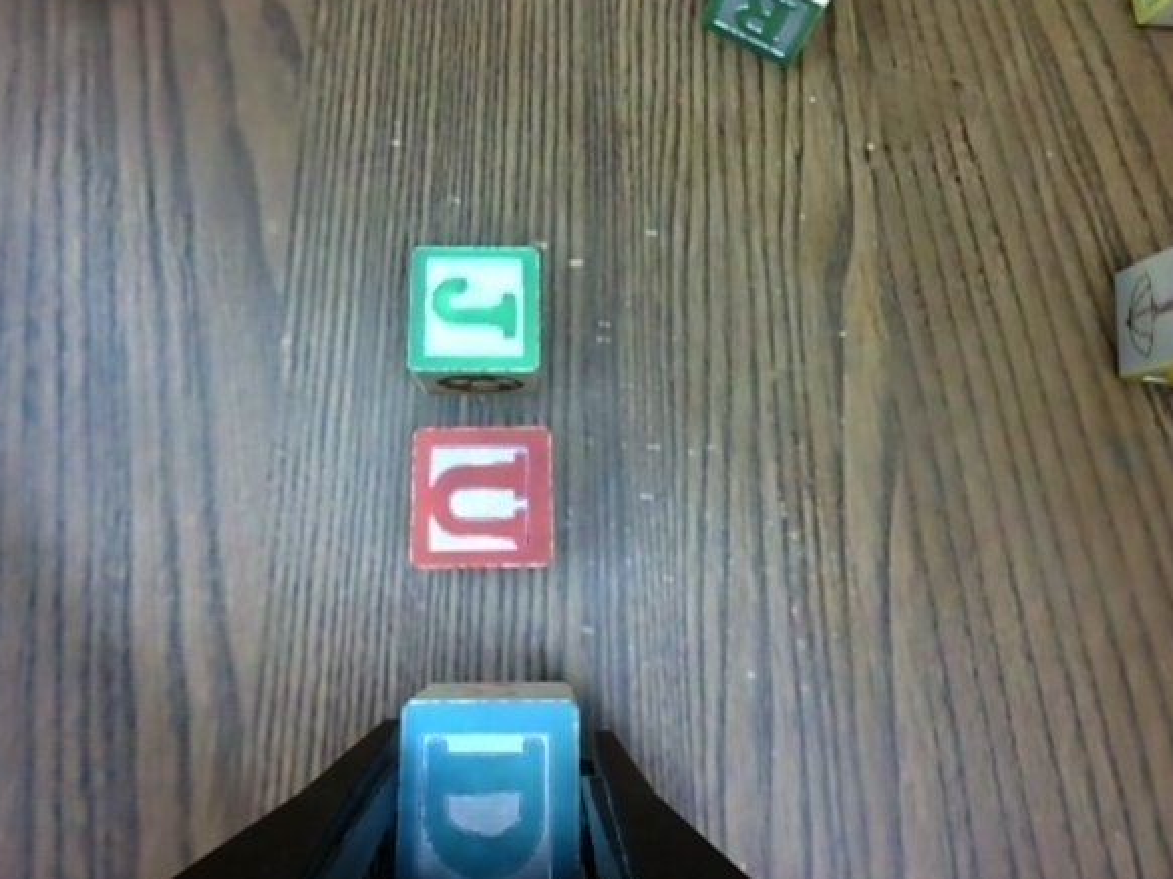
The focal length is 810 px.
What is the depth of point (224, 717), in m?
0.19
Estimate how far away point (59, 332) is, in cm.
21.1
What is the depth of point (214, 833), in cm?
18.3
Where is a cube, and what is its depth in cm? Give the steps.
Pixel: (459, 749)
Edges: (398, 795), (579, 792)
Apparent span = sqrt((579 - 398)**2 + (795 - 792)**2) = 181 px
True span ~ 2.9 cm
Depth = focal length * true span / apparent span = 810 * 2.9 / 181 = 13.0 cm
